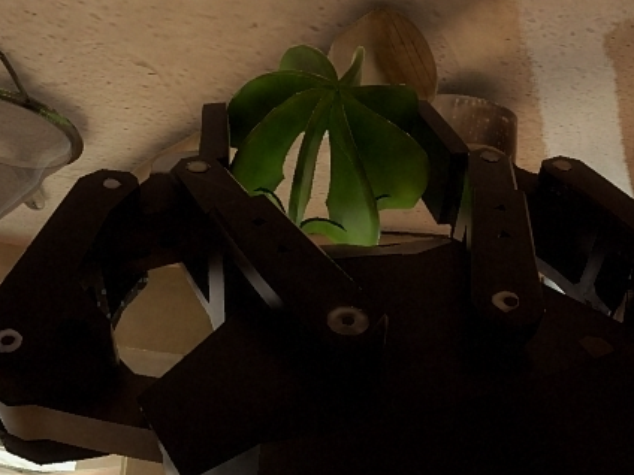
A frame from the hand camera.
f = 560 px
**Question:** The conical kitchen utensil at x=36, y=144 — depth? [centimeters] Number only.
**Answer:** 27.0

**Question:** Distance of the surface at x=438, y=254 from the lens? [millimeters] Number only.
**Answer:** 105

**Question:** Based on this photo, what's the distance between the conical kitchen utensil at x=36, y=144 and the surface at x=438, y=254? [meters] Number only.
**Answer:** 0.243

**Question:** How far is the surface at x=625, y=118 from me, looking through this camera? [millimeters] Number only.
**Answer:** 280

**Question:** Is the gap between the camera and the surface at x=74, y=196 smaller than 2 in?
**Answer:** No

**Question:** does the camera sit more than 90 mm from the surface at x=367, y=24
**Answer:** Yes

